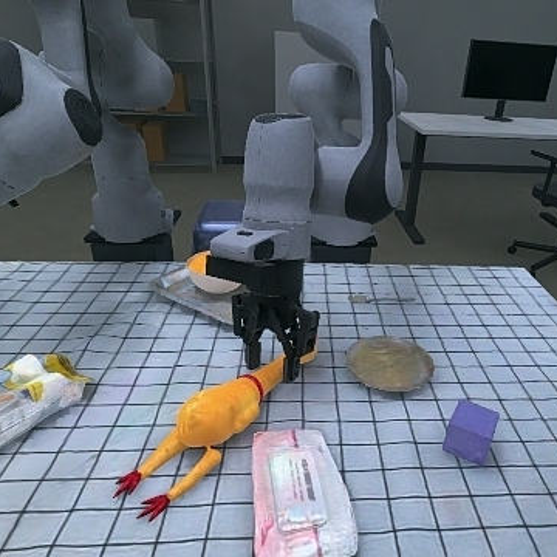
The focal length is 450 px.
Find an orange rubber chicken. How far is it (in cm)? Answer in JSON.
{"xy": [214, 406], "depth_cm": 51.3}
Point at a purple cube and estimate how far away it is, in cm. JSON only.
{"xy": [478, 420], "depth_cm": 53.8}
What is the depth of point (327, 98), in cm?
94.3
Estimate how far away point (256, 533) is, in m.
0.436
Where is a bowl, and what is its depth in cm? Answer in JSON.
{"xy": [214, 287], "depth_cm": 81.2}
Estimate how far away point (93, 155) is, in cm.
95.4
